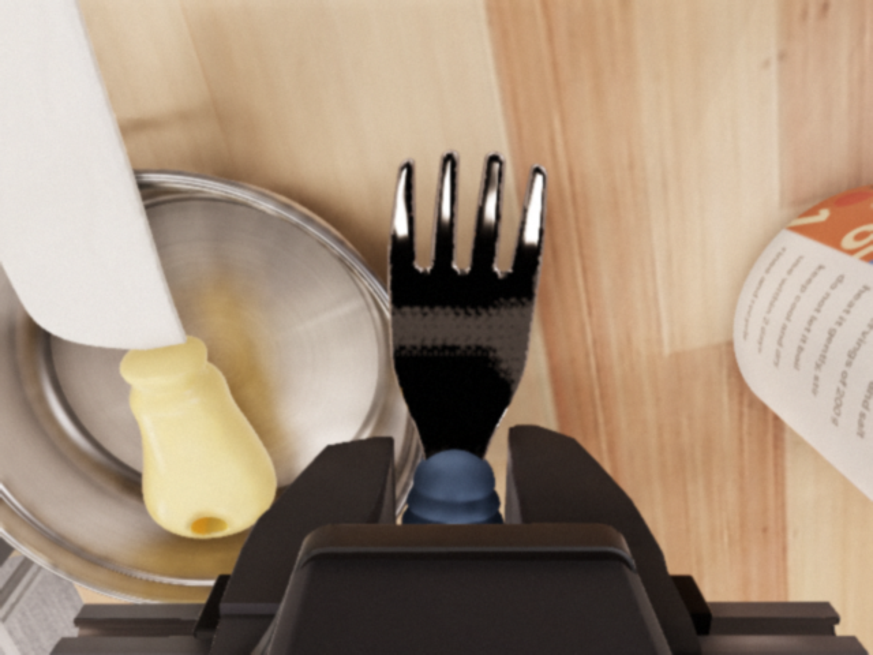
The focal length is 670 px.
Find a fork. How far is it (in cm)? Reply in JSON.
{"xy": [465, 389], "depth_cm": 11.6}
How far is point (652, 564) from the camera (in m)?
0.08
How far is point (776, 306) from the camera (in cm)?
14.6
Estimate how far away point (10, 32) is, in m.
0.10
